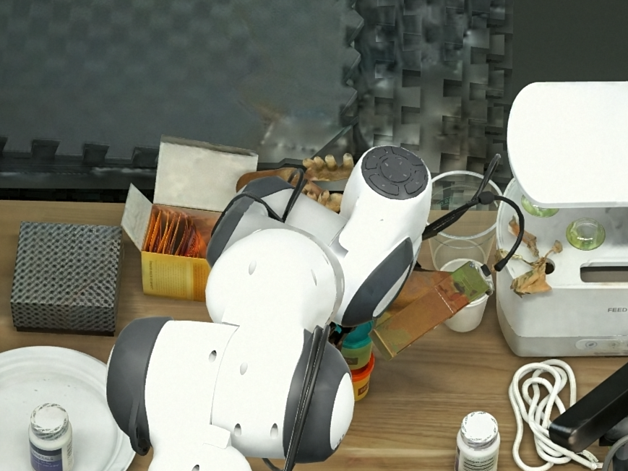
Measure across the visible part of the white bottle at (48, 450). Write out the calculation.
True span: about 4.5 cm
Opposite edges: (29, 452), (72, 449)
Span in pixels = sqrt((72 - 29)^2 + (452 - 449)^2) = 43 px
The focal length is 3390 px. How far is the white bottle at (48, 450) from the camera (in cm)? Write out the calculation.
Depth = focal length * true span / span in pixels = 3390 * 4.5 / 43 = 354.8 cm
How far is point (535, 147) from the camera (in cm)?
352.3
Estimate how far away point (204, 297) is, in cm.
376.0
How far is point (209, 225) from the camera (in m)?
3.762
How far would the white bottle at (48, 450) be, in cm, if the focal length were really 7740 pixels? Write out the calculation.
Depth = focal length * true span / span in pixels = 7740 * 4.5 / 43 = 810.0 cm
